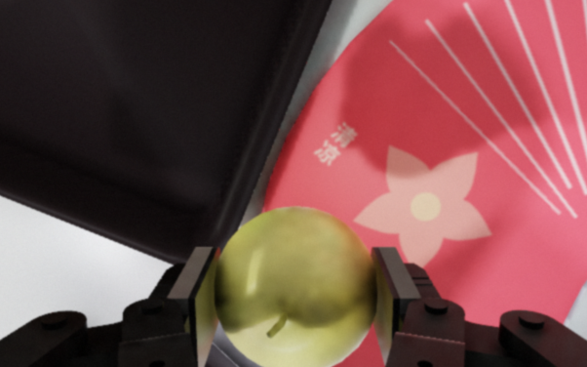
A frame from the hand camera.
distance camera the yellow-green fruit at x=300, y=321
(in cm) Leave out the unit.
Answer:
13.8
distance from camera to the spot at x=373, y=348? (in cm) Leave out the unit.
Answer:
27.2
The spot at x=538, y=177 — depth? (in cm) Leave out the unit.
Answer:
24.7
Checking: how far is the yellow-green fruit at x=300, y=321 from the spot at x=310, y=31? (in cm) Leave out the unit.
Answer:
11.9
